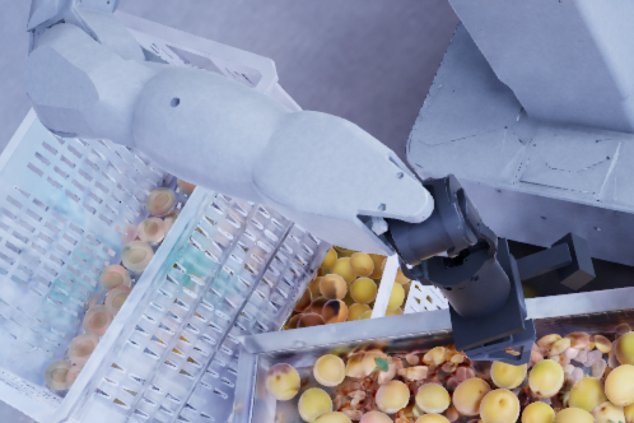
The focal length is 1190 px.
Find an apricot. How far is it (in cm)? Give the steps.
Location: (545, 385)
Opposite edges: (546, 359), (546, 397)
Size in the image = 397 - 359 = 38 px
Actual size: about 3.9 cm
Distance = focal length * actual size / size in the image = 1190 * 3.9 / 38 = 122.1 cm
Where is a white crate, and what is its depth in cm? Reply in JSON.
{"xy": [259, 279], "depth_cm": 154.2}
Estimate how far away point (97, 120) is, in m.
1.15
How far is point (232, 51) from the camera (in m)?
1.47
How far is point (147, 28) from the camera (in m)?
1.56
